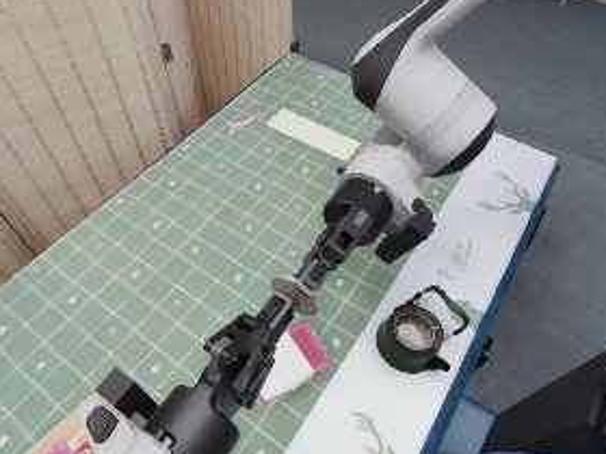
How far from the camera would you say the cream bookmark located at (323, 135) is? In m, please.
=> 0.959
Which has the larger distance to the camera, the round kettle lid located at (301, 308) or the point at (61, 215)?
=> point at (61, 215)
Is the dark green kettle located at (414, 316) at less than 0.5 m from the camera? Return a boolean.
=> false
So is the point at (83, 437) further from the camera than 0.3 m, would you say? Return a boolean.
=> true
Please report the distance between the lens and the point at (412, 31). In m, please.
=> 0.450
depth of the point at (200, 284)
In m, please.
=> 0.724
